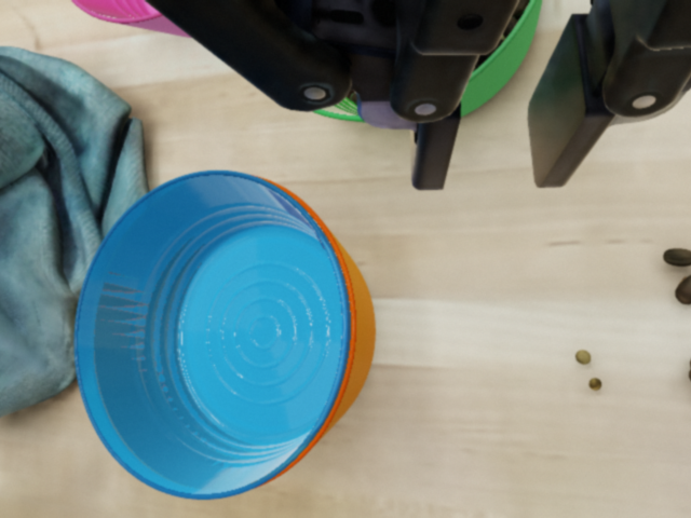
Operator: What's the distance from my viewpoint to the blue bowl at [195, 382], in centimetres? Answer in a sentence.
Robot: The range from the camera to the blue bowl at [195, 382] is 31.3 cm.
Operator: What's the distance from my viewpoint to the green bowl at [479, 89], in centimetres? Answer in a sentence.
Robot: The range from the camera to the green bowl at [479, 89] is 25.4 cm.
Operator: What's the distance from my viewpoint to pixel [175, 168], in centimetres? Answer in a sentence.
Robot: The range from the camera to pixel [175, 168] is 34.6 cm.
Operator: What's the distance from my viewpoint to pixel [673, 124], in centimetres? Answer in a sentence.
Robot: The range from the camera to pixel [673, 124] is 25.6 cm.
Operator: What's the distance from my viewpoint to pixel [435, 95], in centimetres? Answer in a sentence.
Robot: The range from the camera to pixel [435, 95] is 11.8 cm.
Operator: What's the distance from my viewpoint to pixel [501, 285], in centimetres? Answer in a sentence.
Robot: The range from the camera to pixel [501, 285] is 27.4 cm.
